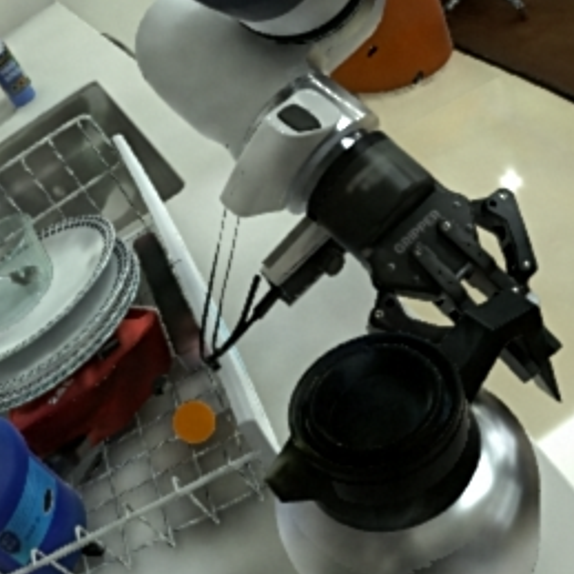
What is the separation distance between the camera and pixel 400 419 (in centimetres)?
34.9

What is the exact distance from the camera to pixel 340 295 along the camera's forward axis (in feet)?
2.413

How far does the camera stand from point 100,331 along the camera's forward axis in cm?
68.2

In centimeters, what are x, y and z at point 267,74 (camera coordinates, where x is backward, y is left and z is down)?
(-43.7, 1.0, -13.8)

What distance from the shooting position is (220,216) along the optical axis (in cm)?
92.4

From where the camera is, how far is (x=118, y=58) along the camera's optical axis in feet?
5.204

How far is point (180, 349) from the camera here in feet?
2.318

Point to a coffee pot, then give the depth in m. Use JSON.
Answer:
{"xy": [404, 470], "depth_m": 0.314}

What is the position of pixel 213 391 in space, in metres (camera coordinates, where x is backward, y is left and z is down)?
(-0.700, 0.075, 0.106)

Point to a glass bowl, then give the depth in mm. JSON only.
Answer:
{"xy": [5, 251], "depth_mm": 838}

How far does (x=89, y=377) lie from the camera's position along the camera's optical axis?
0.662 meters

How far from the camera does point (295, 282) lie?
0.515m
